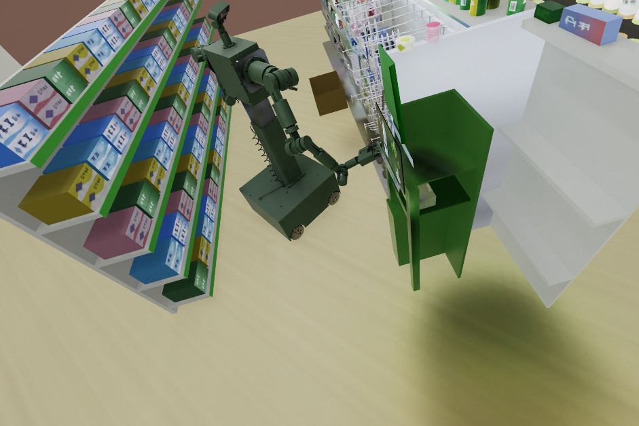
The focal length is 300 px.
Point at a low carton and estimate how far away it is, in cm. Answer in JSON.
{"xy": [547, 15], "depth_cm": 100.9}
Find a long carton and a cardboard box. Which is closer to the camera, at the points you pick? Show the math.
Long carton: at (575, 15), depth ≈ 92.0 cm
Cardboard box: at (330, 98), depth ≈ 326.6 cm
Comparison: 92.0 < 326.6
Closer to the camera: long carton
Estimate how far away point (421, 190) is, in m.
1.341
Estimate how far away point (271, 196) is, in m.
2.228
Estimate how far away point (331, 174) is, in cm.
225.6
